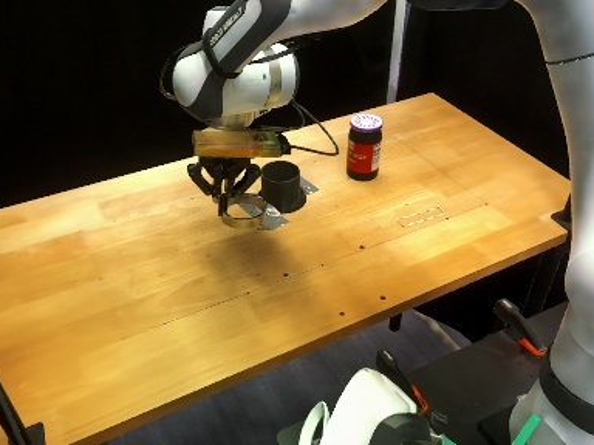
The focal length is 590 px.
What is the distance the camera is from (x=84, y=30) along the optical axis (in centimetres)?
130.9

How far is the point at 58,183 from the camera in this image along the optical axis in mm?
1515

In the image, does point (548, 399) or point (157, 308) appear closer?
point (548, 399)

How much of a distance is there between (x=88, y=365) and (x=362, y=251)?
506 mm

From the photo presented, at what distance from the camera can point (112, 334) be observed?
3.065 feet

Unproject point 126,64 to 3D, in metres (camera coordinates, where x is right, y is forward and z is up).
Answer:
(-0.403, 1.392, 0.374)

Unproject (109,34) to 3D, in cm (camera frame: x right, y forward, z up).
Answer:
(-42.6, 133.8, 42.6)

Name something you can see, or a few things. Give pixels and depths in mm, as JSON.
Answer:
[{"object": "white curved band", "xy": [317, 410], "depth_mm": 805}, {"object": "dark jar", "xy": [358, 142], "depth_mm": 1203}, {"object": "tape roll", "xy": [256, 223], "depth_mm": 1042}]

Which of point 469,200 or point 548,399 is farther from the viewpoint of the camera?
point 469,200

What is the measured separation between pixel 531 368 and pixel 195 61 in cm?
67.2

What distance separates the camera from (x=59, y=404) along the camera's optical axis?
83.5 centimetres

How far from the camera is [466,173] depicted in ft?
4.23

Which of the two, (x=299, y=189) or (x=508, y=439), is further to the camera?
(x=299, y=189)

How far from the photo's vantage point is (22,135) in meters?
1.40

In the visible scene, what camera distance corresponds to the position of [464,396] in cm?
86.6

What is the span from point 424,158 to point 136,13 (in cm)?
72.5

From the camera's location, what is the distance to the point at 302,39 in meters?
0.72

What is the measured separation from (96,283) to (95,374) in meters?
0.20
